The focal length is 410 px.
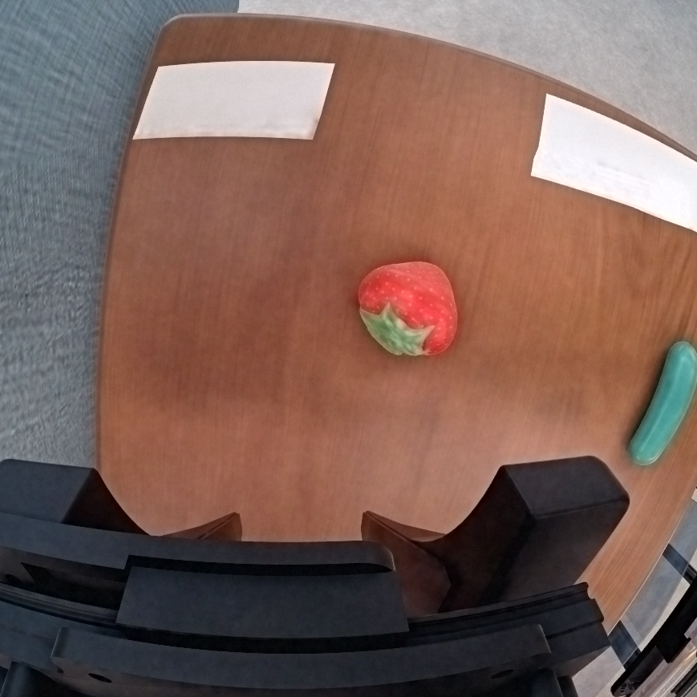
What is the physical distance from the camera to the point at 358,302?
7.31 inches

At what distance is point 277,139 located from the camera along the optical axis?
0.17 meters

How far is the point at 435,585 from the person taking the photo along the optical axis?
0.07m

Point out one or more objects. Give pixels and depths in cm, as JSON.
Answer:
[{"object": "toy fruit", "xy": [389, 309], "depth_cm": 15.1}, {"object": "green cucumber", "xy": [681, 368], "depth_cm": 17.3}]

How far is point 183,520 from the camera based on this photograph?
20.7 centimetres

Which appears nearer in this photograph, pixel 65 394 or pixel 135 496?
pixel 65 394

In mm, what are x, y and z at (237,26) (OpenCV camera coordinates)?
(-54, -164, 159)

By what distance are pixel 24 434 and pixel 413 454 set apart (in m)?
0.19

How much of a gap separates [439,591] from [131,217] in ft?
0.66

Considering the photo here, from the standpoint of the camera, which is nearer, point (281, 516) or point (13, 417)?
point (13, 417)

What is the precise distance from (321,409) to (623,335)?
0.542 feet

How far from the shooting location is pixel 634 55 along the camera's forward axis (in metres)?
0.72

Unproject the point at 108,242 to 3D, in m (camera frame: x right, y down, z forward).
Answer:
(-0.122, -0.055, 0.182)

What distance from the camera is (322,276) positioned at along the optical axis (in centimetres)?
18.4

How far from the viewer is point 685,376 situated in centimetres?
17.1

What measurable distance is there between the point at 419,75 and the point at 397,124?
0.098 feet

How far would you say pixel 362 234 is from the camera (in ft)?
0.59

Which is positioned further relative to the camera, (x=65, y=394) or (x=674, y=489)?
(x=674, y=489)
